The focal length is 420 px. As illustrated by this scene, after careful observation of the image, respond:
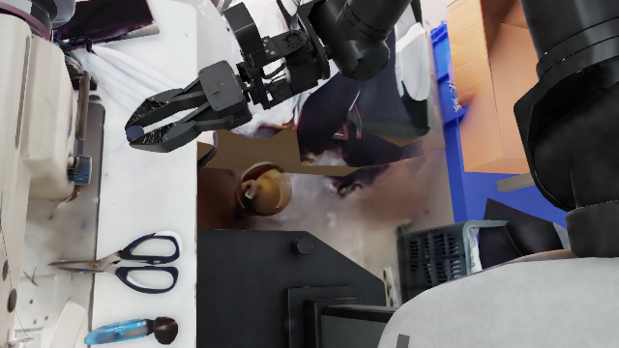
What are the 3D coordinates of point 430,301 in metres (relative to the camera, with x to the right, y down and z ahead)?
(0.119, 0.125, 0.415)

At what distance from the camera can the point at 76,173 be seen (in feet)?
1.79

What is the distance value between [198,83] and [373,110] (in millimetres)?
635

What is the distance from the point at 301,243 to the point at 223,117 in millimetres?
694

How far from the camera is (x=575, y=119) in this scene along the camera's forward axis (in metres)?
0.32

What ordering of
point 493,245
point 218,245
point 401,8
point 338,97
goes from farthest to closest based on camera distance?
point 493,245 → point 218,245 → point 338,97 → point 401,8

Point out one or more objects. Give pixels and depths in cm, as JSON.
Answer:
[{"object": "black scissors", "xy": [107, 262], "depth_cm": 59.3}, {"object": "sewing machine dial", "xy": [80, 176], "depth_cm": 54.9}, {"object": "grey fabric panel", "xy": [408, 87], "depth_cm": 124.3}, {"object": "white fabric strips", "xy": [100, 67], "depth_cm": 62.4}]

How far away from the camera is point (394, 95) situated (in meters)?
1.17

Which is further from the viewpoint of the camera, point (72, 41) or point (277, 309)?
point (277, 309)

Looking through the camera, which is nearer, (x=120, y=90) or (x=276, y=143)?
(x=120, y=90)

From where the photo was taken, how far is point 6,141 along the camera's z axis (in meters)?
0.39

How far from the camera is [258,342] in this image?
3.764ft

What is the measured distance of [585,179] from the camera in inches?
12.09

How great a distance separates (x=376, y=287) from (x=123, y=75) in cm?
98.4

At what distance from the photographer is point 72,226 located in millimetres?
590

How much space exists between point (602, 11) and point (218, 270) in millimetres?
1037

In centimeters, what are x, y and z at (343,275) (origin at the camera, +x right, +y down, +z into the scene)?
(10.5, 31.3, 129.5)

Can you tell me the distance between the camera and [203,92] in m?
0.60
